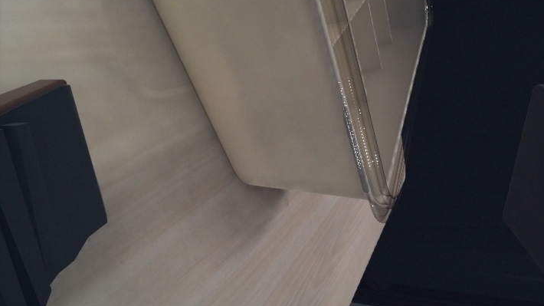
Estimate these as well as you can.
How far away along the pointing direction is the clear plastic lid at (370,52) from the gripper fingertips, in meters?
approx. 0.131 meters
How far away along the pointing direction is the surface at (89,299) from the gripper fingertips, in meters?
approx. 0.039 meters
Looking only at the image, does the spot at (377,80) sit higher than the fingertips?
yes
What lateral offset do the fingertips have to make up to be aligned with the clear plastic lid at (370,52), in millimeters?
right 31 millimeters
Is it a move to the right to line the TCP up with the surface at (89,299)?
no
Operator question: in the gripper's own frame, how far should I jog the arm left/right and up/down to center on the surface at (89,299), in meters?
left 0.076 meters; down 0.078 meters
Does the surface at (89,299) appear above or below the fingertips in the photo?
below
